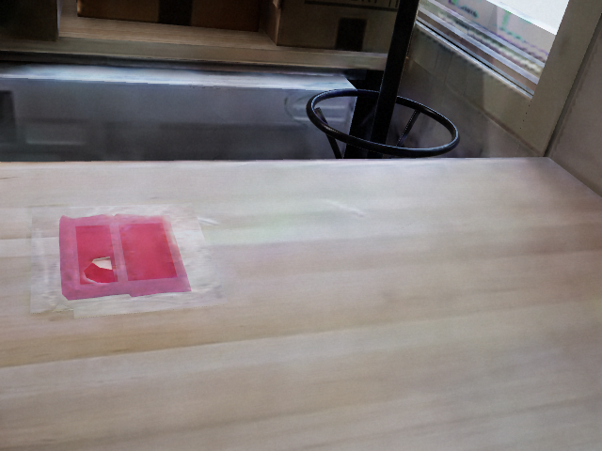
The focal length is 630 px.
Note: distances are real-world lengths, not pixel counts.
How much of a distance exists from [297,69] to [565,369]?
108.6 centimetres

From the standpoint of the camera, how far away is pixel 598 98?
1075 mm

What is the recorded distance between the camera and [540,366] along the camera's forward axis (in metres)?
0.675

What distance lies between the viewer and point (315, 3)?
1484 mm

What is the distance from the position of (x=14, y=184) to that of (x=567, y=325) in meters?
0.706

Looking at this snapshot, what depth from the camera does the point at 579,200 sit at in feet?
3.428

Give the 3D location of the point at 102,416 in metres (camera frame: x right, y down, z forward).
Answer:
(-0.167, 0.161, 0.531)

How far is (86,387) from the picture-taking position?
554 mm

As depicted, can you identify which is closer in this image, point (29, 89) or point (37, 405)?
point (37, 405)

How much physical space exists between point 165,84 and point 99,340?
904mm

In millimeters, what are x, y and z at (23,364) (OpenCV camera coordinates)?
(-249, 124, 565)

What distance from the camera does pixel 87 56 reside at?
1.401 metres

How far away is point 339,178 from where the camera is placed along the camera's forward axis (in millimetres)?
973

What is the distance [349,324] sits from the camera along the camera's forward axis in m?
0.683

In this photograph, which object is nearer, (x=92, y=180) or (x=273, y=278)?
(x=273, y=278)

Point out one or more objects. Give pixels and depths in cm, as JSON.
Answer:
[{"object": "red sheet", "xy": [167, 259], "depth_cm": 72.5}, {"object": "coat stand", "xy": [389, 77], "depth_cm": 124.3}]

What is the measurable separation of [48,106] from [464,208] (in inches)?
35.60

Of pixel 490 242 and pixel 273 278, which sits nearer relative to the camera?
pixel 273 278
